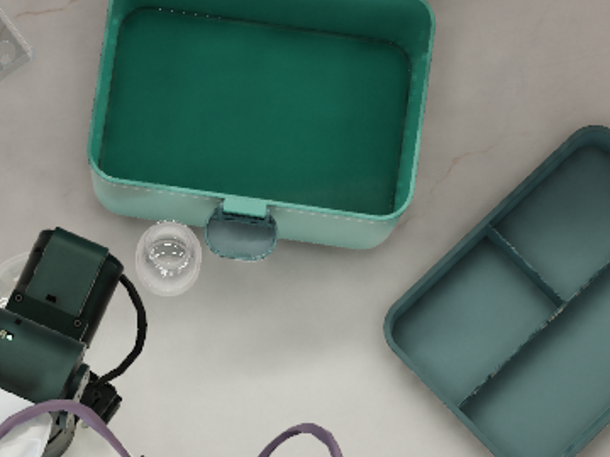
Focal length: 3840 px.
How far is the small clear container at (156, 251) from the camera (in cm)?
250.2
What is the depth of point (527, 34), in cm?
264.5
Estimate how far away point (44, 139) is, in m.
2.62
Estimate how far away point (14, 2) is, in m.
2.64
